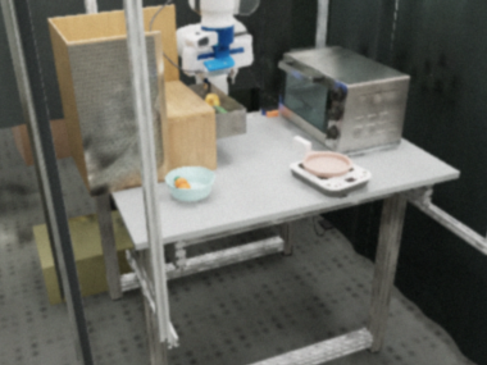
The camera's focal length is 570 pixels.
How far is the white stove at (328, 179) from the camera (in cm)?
147.9
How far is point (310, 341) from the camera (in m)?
2.214
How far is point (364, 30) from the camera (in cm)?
225.0
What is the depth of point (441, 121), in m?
1.935
